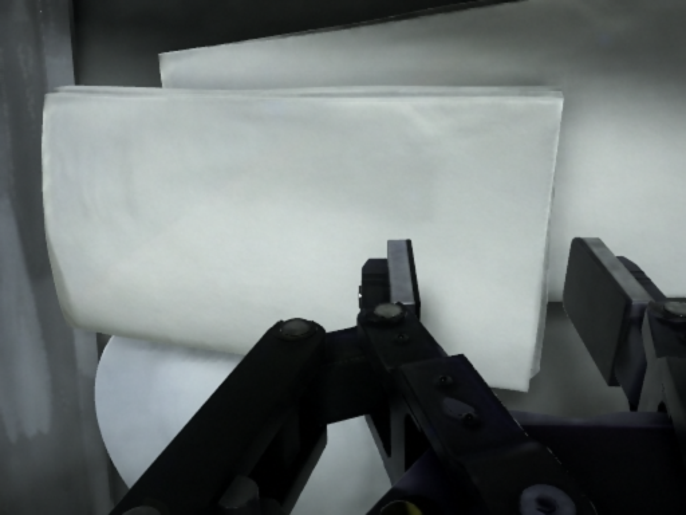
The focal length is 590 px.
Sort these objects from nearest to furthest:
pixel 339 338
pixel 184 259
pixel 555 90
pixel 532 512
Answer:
pixel 532 512 → pixel 339 338 → pixel 555 90 → pixel 184 259

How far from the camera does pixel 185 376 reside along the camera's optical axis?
0.337 meters

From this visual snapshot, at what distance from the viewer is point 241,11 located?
0.818ft

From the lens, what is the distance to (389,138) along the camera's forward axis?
7.57 inches

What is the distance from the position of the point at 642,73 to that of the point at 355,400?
5.54 inches

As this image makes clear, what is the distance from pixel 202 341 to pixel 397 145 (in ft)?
0.399

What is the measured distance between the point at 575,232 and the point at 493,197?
37mm

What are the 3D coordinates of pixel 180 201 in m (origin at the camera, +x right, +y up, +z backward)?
(-0.061, 0.021, -0.223)

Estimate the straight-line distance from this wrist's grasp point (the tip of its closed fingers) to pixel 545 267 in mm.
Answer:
53

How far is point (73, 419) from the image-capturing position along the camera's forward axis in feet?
1.183

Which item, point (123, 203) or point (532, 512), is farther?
point (123, 203)

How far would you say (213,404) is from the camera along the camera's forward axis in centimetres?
9.5

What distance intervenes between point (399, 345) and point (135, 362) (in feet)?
0.858

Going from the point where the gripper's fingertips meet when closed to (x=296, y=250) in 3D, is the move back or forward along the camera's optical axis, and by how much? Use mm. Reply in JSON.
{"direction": "forward", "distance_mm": 51}

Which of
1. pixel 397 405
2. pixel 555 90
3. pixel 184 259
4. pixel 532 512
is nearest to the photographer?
pixel 532 512

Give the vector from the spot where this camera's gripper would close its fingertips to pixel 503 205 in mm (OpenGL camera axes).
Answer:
(13, 20, -29)

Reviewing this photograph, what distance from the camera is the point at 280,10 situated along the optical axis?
244 millimetres

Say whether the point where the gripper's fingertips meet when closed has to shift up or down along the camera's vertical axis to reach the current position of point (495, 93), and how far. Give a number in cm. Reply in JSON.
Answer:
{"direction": "up", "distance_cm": 5.5}

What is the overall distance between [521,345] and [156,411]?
233 mm

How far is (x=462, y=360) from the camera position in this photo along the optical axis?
0.097m

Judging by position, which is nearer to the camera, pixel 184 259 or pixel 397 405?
pixel 397 405

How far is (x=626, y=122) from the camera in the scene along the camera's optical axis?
0.628ft

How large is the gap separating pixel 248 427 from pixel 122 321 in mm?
190

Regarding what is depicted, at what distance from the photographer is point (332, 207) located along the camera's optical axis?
8.13 inches

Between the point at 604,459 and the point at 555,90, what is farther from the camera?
the point at 555,90

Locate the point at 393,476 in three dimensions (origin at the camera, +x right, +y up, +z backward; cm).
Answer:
(0.9, -4.1, -11.1)

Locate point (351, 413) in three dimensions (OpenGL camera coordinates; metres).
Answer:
(0.002, -0.032, -0.121)
